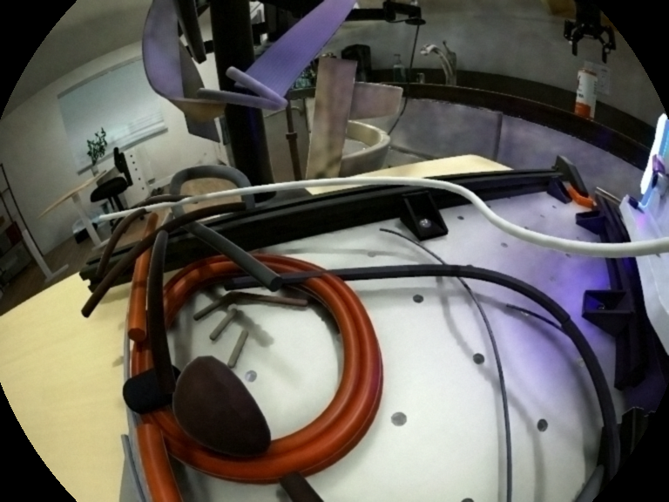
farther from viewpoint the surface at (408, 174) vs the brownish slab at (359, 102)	The surface at (408, 174).
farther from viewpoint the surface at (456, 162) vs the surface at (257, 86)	The surface at (456, 162).
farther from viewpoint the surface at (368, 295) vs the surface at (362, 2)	The surface at (362, 2).
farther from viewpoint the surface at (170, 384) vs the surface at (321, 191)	The surface at (321, 191).
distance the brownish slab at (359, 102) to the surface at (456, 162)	16.9 centimeters.
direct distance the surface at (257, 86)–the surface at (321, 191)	14.5 centimeters.
